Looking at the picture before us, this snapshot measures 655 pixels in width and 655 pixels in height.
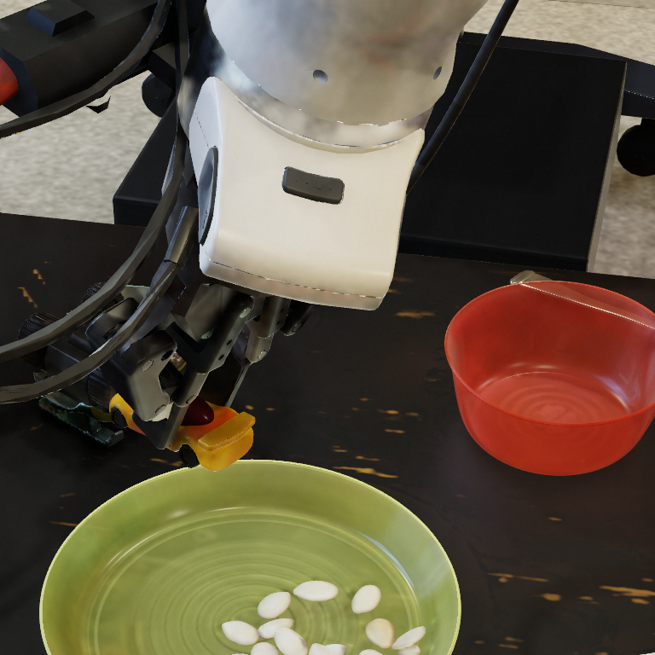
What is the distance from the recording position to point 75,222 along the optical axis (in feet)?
3.48

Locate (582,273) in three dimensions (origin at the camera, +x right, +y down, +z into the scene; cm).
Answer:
(14.9, -3.2, 103.0)

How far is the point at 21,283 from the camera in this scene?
1.00 meters

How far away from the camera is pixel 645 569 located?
32.55 inches

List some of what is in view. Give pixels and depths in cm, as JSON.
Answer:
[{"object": "small toy car", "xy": [217, 441], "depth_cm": 75.2}, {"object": "black cable", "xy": [476, 69], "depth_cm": 105.2}, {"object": "pumpkin seed", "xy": [271, 601], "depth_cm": 79.5}, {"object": "red bowl", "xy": [564, 426], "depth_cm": 83.8}]

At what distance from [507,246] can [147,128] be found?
24.32 inches

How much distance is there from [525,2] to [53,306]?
4.598 feet

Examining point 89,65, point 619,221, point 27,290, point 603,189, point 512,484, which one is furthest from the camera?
point 619,221

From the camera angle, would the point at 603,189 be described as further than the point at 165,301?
Yes

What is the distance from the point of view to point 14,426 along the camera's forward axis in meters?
0.90

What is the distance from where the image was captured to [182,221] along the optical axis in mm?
618

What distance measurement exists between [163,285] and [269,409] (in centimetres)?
31.1

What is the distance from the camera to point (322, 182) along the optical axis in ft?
1.91

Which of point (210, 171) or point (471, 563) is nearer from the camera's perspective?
point (210, 171)

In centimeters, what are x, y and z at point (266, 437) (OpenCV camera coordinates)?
(-3.1, 5.6, 89.9)

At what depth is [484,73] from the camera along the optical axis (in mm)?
1737

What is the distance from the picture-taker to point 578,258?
1.48 metres

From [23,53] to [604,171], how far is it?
3.398ft
